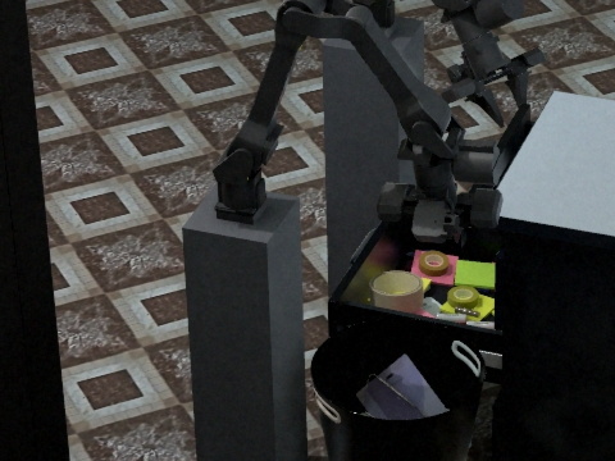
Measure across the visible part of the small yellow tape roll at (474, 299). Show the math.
Real size ≈ 5.3 cm
Edges: (447, 297), (478, 297)
Size in pixels = 478 - 447 = 31 px
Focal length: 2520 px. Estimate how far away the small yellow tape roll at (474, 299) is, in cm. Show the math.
Distance from the camera = focal length × real size / size in pixels = 2520 × 5.3 / 31 = 430.8 cm
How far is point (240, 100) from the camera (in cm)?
529.6
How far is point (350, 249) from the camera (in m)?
4.571
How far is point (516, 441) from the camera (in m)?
4.117
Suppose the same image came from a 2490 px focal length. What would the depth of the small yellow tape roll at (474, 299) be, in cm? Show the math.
Distance from the camera = focal length × real size / size in pixels = 2490 × 5.3 / 31 = 425.7 cm
